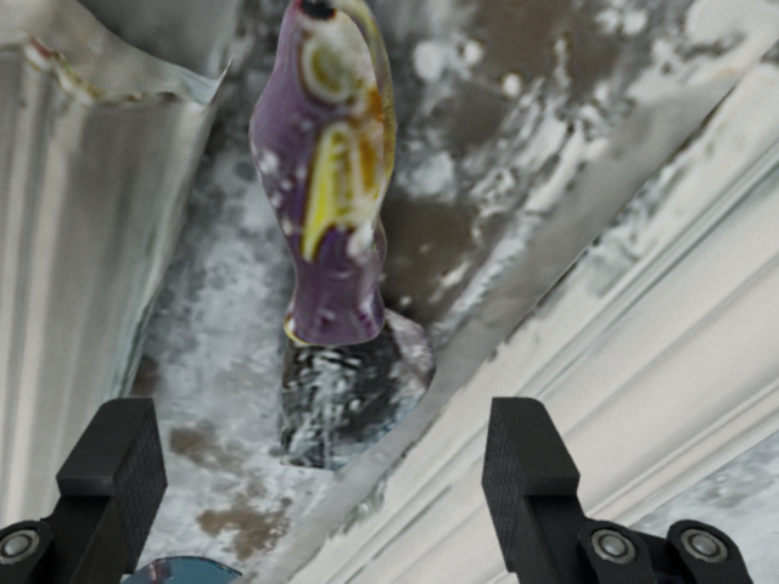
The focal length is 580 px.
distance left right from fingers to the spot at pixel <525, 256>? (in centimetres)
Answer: right by 5.9 centimetres
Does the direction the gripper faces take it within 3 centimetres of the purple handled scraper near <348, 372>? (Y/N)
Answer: N
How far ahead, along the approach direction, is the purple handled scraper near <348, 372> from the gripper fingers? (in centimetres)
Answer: 9.2 centimetres
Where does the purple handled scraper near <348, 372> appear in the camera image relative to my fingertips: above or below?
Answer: above
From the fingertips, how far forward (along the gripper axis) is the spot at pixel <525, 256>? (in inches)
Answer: 3.6 inches
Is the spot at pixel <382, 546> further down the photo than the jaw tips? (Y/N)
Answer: Y
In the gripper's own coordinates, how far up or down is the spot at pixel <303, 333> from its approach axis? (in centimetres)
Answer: down by 1.9 centimetres
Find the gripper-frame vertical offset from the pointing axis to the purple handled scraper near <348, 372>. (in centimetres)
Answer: down by 4.4 centimetres
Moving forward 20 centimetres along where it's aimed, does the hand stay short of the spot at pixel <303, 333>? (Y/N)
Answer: N
